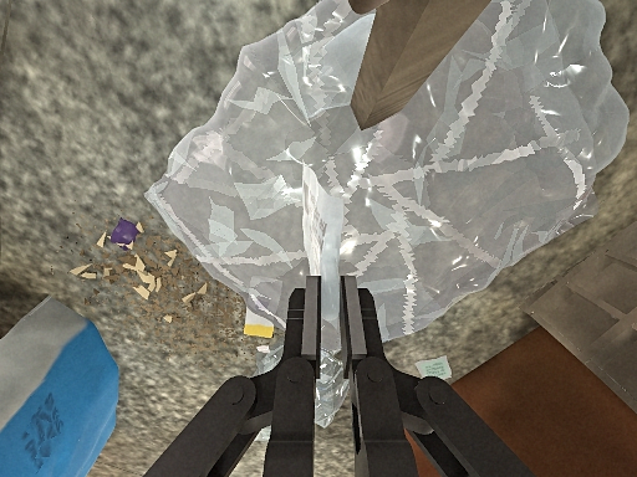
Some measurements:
### Length of the straight line joining the spot at pixel (554, 357) and the small square packet seen at (432, 370)?
(A) 0.228 m
(B) 0.140 m
(C) 0.052 m
(D) 0.085 m
B

### Is the small square packet seen at (432, 370) nearer the camera than the spot at pixel (373, 343) is?
(A) No
(B) Yes
A

### How far does the spot at pixel (18, 445) lie from the point of view of this shot?
(A) 0.168 m
(B) 0.110 m
(C) 0.257 m
C

### Which object has the greater depth, the spot at pixel (296, 333) or the spot at pixel (554, 357)?
(A) the spot at pixel (296, 333)
(B) the spot at pixel (554, 357)
B

### How far away from the viewer does the spot at pixel (301, 338) sit?
(A) 0.103 m
(B) 0.024 m
(C) 0.012 m
(D) 0.050 m
A

### Looking at this photo, what's the depth of the spot at pixel (57, 457)?
(A) 0.300 m
(B) 0.447 m
(C) 0.667 m
A

### So how far away from us is the spot at pixel (304, 462) in this picture?
(A) 0.498 m
(B) 0.257 m
(C) 0.133 m
(D) 0.068 m
D

